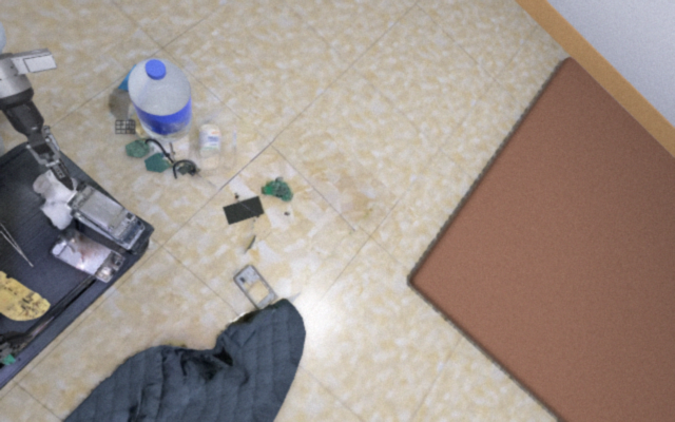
Tell me the distance between the camera and the black rectangular sheet @ (254, 208). No need to be exact.
=> Close to 4 feet.
Which has more distance from the camera: the large water bottle @ (160, 120) or pixel (230, 198)?
=> Pixel (230, 198), by depth.
Check whether the distance from the camera to pixel (44, 219) is below 2 feet. Yes or no?
=> No
Tell me how far into the scene pixel (153, 184) sits, measured from the camera. No need to be exact.
=> Depth: 4 feet.
